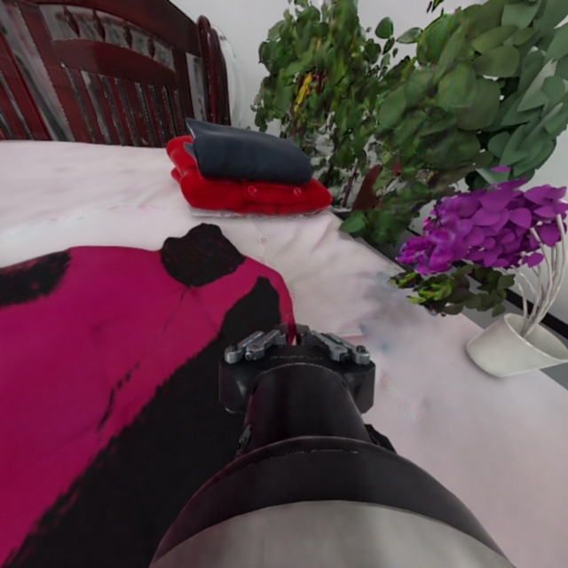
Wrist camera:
1. Which of these is closer to the viewer: the folded red garment at [203, 193] or the purple flowers at [456, 222]?
purple flowers
2. Is the distance from the camera to the leafy green plant at [344, 31] smaller than the distance from the camera to point [402, 440]? Return a boolean.
False
3. Please compute the straight-line distance between the purple flowers at [456, 222] and the folded red garment at [203, 193]. Report lengths in centimetres. Leave out the unit.
44.3
4. Say the depth of the folded dark grey garment at [220, 149]. Report lengths in centimetres. Leave out the unit.
38.8
5. Do you think point [106, 212] or point [136, 256] is closer to the camera?
point [136, 256]
6. Would you say point [131, 239] sits under 60 centimeters away from the camera? Return a boolean.
True
